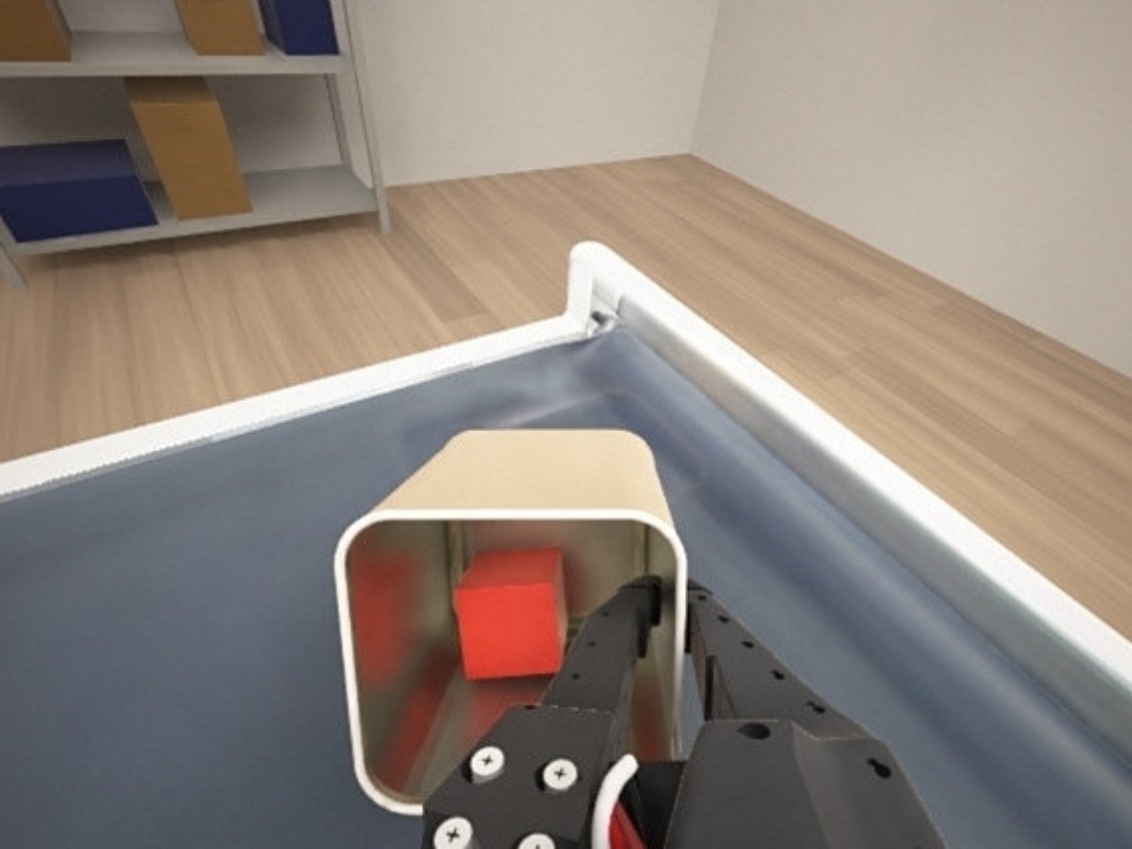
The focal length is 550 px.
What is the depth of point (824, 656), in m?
0.232
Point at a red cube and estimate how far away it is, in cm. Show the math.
Position in the image: (499, 628)
Edges: (506, 550), (516, 675)
Size in pixels = √((516 - 506)² + (675 - 550)²) = 125 px
Real size ≈ 4.0 cm
Distance = focal length × real size / size in pixels = 550 × 4.0 / 125 = 17.6 cm
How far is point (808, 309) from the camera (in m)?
1.954
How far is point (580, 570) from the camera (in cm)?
19.8
